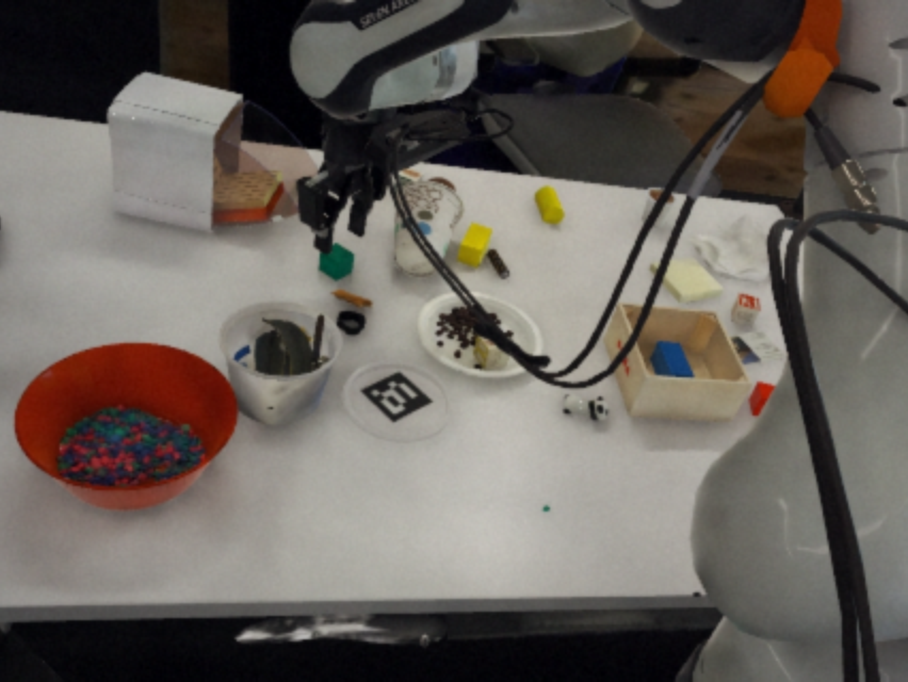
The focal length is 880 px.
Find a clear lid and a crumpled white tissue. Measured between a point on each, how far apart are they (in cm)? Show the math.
Clear lid: pixel (380, 395), depth ≈ 93.1 cm
Crumpled white tissue: pixel (742, 235), depth ≈ 134.1 cm
Difference across the image ≈ 53.6 cm
Depth difference = 134.1 − 93.1 = 41.0 cm
Total distance = √(difference across the image² + depth difference²) = √(53.6² + 41.0²) = 67.5 cm
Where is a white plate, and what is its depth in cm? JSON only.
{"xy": [448, 359], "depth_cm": 97.8}
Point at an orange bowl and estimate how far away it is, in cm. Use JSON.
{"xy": [86, 380], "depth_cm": 79.9}
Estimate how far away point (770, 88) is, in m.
0.440
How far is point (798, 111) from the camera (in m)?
0.441
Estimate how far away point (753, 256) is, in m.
1.304
